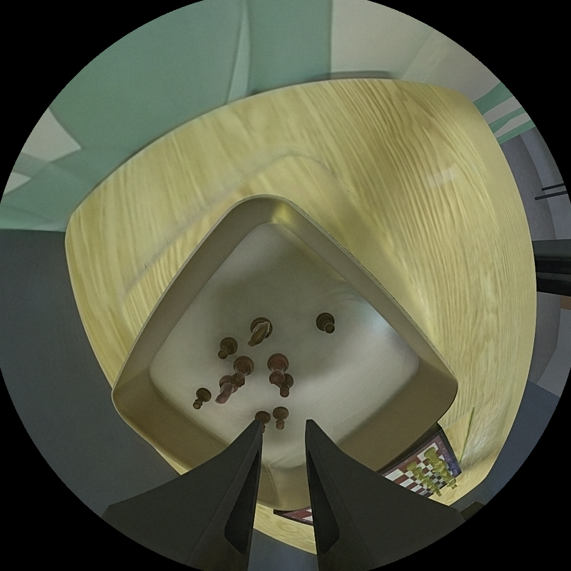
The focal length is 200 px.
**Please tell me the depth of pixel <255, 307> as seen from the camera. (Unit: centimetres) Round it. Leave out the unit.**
14

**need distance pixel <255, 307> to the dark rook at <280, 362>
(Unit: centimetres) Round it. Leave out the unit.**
4

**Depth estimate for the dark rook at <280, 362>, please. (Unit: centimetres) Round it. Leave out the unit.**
13

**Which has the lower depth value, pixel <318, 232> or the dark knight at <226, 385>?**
pixel <318, 232>

